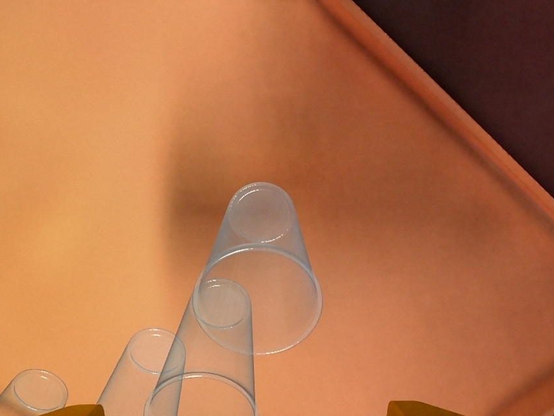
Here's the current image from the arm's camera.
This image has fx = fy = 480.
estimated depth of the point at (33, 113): 6.0 in
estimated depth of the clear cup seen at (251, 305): 5.5 in
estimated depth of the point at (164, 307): 7.2 in
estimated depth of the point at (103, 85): 5.9 in
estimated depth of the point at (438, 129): 6.1 in
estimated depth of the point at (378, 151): 6.2 in
